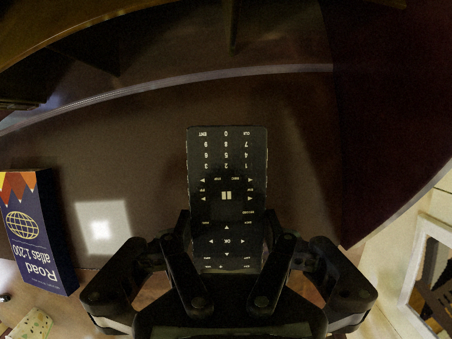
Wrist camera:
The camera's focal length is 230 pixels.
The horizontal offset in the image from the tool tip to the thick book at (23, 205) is 0.279 m left.
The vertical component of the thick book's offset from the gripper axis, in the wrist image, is 0.022 m down.
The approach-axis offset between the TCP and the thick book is 0.037 m.
